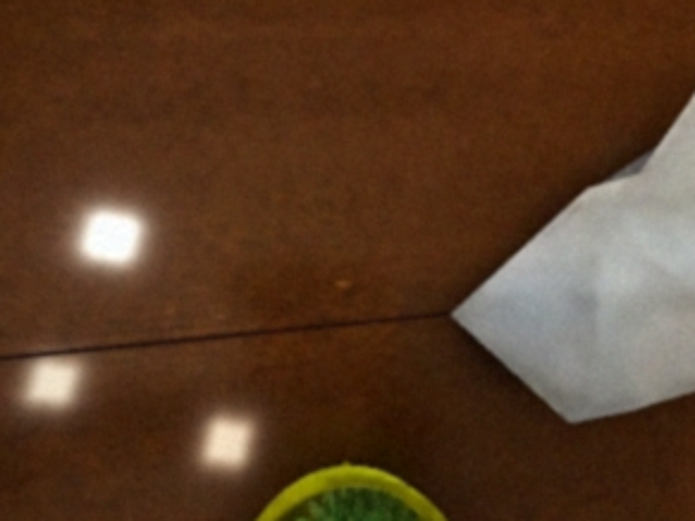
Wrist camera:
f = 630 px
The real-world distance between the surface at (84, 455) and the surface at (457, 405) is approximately 10.8 cm.
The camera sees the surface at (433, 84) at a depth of 20.2 cm.
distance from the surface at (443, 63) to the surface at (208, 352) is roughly 11.7 cm
